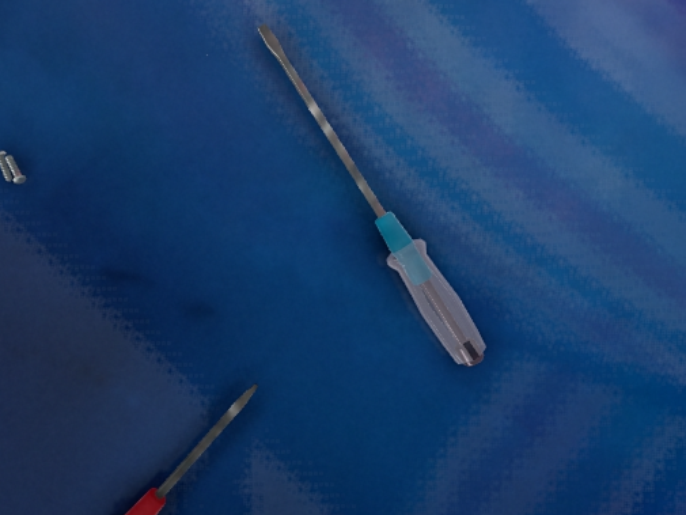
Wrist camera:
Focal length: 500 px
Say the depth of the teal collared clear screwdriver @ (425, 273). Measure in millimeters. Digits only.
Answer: 164
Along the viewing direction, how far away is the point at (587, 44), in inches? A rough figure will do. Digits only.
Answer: 7
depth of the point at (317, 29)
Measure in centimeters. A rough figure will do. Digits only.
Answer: 17
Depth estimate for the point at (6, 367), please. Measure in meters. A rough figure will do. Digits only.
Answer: 0.16
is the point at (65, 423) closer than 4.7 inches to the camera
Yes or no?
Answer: No.
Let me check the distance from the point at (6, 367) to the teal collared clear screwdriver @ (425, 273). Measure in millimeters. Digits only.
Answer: 140
